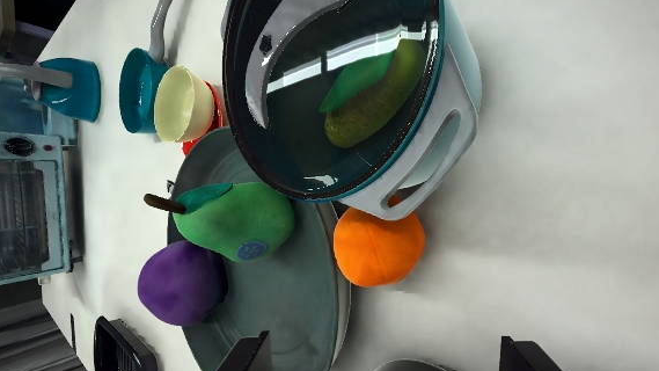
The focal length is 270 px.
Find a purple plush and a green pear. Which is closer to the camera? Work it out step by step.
Purple plush: pixel (177, 273), depth ≈ 25.5 cm
Green pear: pixel (231, 219), depth ≈ 18.0 cm
Compare the depths: 18.0 < 25.5
Closer to the camera: green pear
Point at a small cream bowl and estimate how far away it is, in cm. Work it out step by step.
Position in the image: (175, 96)
Opposite edges: (184, 66), (184, 142)
Apparent size = 142 - 66 = 76 px
Physical size ≈ 7.9 cm
Depth = focal length × physical size / apparent size = 270 × 7.9 / 76 = 28.1 cm
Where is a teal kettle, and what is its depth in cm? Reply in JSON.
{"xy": [75, 95], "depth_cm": 51.2}
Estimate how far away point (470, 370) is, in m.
0.161
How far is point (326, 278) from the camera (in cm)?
21.2
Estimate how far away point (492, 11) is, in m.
0.147
